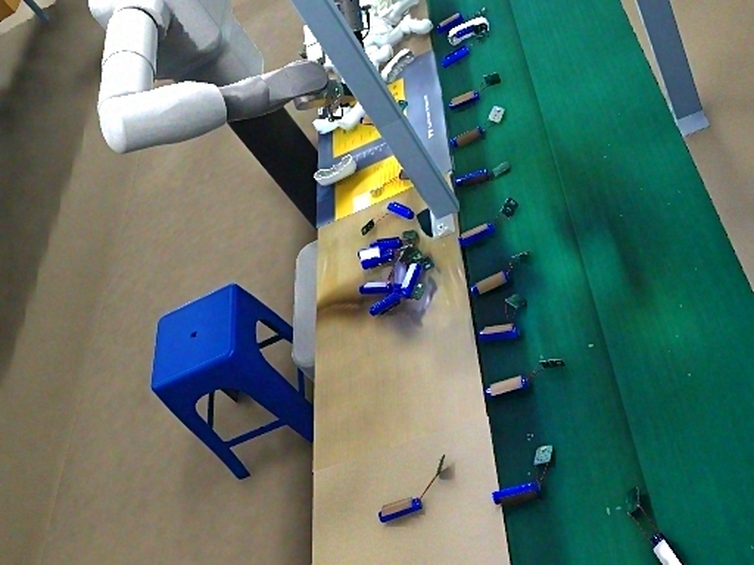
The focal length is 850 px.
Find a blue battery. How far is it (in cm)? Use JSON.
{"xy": [477, 233], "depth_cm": 154.8}
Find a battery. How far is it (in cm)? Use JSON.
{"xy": [495, 280], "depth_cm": 146.5}
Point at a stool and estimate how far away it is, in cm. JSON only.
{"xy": [206, 324], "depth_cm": 231.2}
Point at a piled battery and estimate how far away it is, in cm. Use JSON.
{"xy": [411, 283], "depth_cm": 155.2}
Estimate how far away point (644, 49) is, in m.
1.655
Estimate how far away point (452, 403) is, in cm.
136.3
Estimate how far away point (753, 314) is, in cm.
121.0
